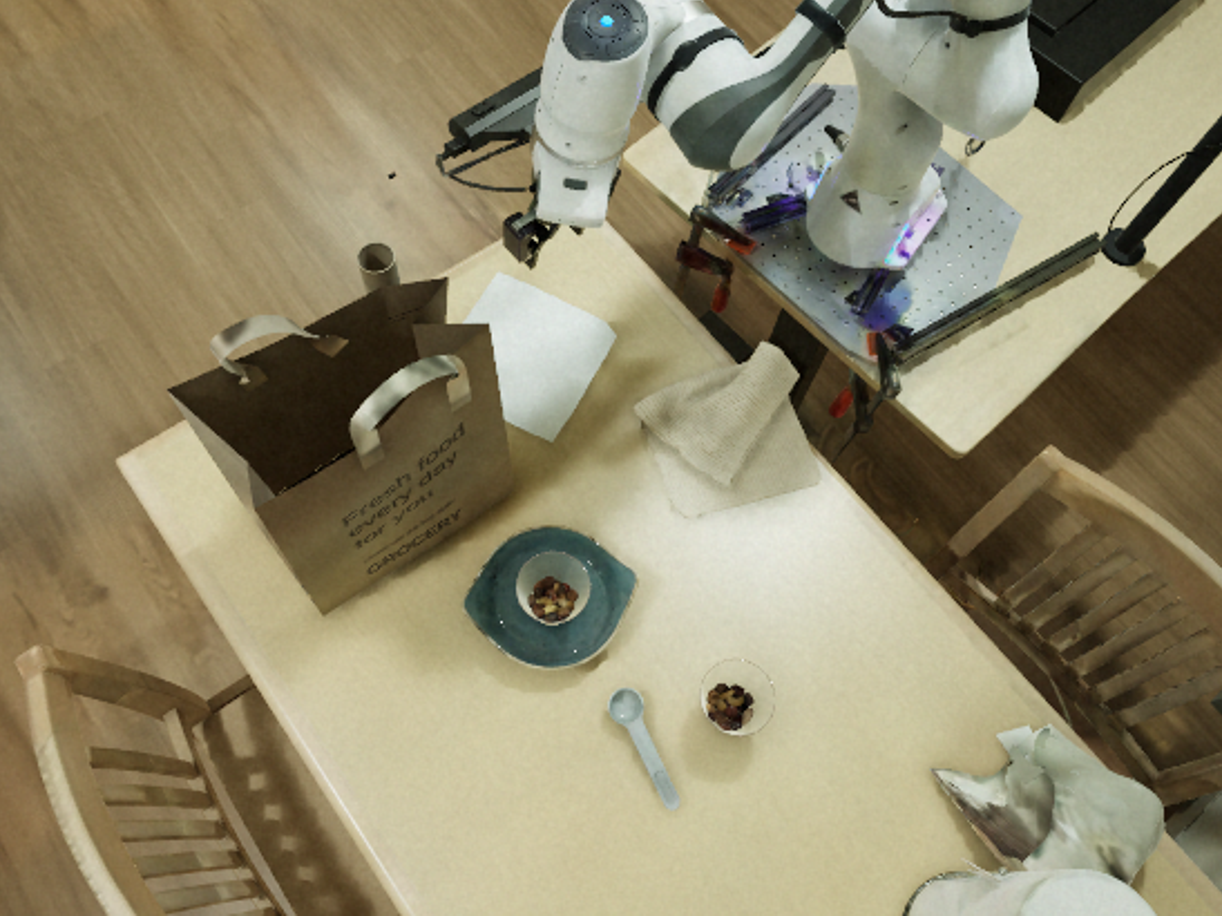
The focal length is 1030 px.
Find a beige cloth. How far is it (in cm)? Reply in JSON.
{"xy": [698, 418], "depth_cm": 139.9}
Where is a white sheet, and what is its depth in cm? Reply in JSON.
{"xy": [521, 318], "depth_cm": 146.8}
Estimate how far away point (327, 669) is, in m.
1.240
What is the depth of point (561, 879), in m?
1.158
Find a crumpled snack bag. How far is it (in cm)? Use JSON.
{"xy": [1095, 805], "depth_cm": 112.7}
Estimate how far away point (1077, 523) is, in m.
2.245
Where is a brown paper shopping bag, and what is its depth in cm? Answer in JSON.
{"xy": [378, 345], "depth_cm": 116.8}
